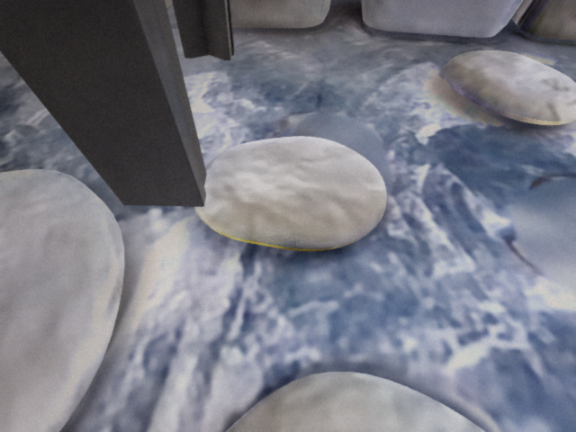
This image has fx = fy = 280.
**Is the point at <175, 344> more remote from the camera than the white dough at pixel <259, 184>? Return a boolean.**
False

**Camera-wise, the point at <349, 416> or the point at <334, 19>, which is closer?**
point at <349, 416>

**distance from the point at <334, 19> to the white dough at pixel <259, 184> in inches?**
11.0

